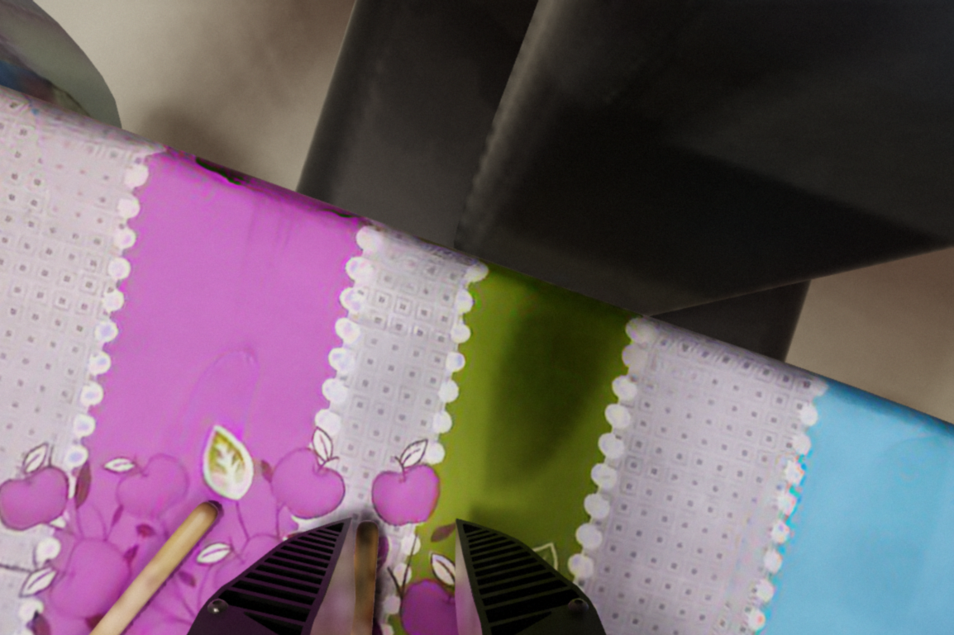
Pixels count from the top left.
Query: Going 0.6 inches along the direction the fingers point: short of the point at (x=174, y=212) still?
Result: Yes
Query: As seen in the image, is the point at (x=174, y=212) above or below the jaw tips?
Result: In the image, the point at (x=174, y=212) is above the jaw tips.
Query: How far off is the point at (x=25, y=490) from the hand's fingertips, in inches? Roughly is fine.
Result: Right now, the point at (x=25, y=490) is 4 inches from the gripper tips.
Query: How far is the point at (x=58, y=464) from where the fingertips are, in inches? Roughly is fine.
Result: The Euclidean distance from the gripper fingertips to the point at (x=58, y=464) is 4 inches.
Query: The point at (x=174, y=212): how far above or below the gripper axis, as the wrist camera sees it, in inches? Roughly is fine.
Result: Seen from the wrist camera, the point at (x=174, y=212) sits off the gripper axis vertically, at 3 inches up.
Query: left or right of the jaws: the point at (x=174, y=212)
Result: The side of the gripper that the point at (x=174, y=212) is on is the left.
